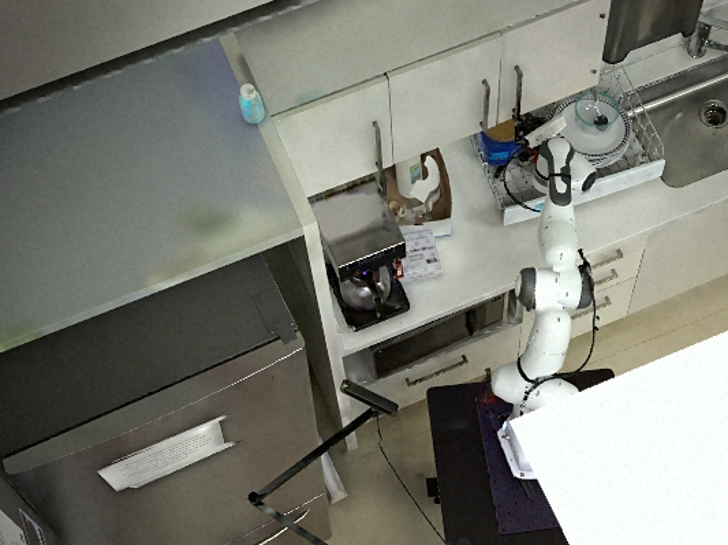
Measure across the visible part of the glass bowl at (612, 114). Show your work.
Real span ≈ 15.9 cm
Edge pixels: (584, 133), (605, 93)
Span in the image = √((605 − 584)² + (133 − 93)²) = 45 px
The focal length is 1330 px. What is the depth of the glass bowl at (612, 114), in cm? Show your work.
Distance from the camera = focal length × real span / span in the image = 1330 × 15.9 / 45 = 469.9 cm
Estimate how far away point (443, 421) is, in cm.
416.0
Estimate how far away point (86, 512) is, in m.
3.616
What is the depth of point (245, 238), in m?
3.439
